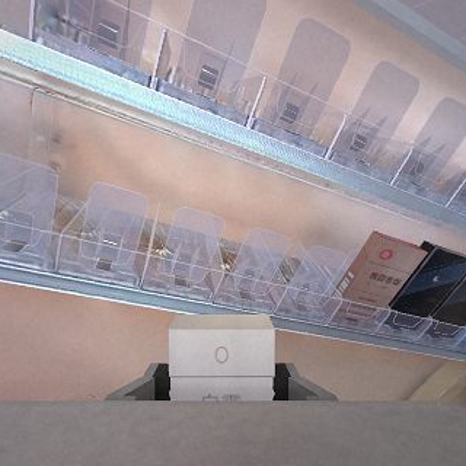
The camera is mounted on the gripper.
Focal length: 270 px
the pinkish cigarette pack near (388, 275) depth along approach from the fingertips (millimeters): 97
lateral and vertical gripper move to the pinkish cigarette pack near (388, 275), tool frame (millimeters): 155 right, then 39 up
